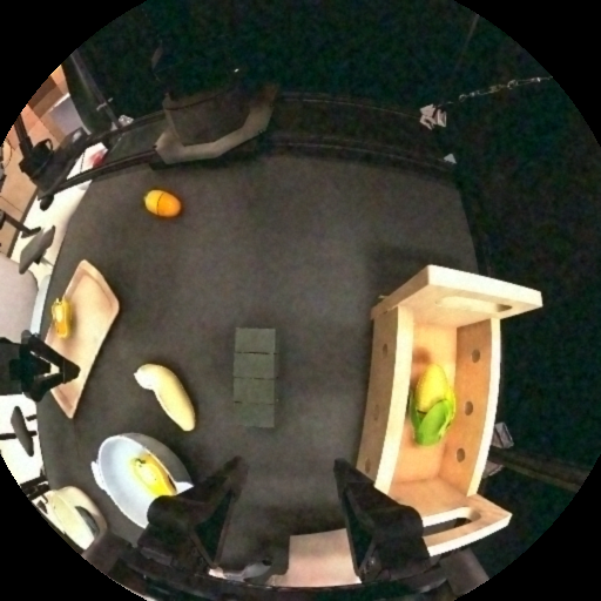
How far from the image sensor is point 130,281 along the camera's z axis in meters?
0.253

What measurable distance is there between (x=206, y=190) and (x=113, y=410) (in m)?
0.328

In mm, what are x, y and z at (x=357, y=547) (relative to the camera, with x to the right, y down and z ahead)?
(29, 125, 67)

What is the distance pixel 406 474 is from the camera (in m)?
0.186

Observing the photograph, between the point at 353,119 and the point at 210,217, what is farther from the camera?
the point at 353,119

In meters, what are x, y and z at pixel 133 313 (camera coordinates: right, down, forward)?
(-0.213, 0.017, 0.242)

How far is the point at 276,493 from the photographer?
192mm

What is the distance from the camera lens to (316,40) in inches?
8.63

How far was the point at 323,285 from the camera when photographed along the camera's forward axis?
25.0cm

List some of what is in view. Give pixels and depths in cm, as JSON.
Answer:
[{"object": "rectangular block", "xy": [267, 367], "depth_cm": 19.3}, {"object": "corn cob", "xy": [417, 433], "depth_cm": 17.7}, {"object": "banana", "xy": [177, 402], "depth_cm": 19.1}, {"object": "orange toy food", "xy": [168, 203], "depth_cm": 24.9}]

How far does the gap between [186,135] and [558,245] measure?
496mm

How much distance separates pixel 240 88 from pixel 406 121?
13.03 inches

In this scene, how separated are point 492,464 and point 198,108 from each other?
0.585 metres

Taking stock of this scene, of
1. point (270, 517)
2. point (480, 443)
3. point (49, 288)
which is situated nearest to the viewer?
point (480, 443)

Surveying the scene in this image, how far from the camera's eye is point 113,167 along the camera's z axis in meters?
0.302

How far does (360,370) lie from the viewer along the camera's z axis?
0.228 meters

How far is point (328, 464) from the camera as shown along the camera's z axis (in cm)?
20.2

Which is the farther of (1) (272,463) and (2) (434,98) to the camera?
(2) (434,98)
